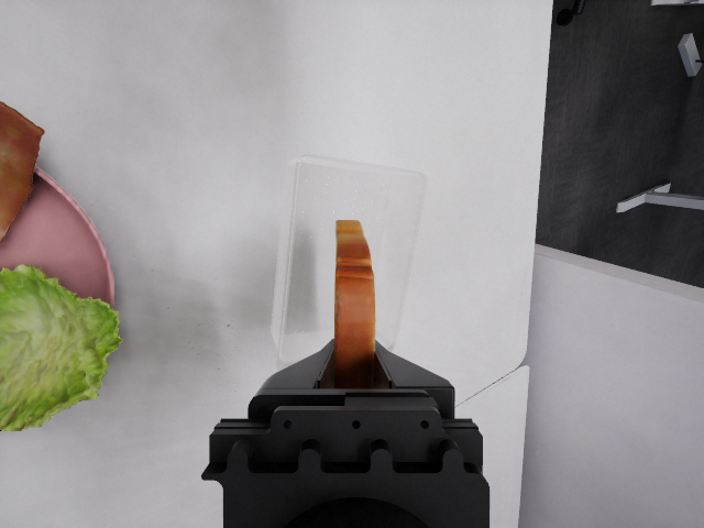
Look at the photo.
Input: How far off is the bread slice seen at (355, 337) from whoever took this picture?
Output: approximately 6.7 inches
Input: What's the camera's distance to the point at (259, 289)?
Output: approximately 13.8 inches
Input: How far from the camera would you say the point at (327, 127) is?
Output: approximately 13.2 inches
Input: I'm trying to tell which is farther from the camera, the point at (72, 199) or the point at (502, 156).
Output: the point at (502, 156)
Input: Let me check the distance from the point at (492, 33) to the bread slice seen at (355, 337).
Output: approximately 15.7 inches
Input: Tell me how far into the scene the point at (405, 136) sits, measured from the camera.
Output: approximately 15.0 inches
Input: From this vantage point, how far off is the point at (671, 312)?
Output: approximately 16.7 inches
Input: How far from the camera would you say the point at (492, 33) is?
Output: approximately 15.6 inches
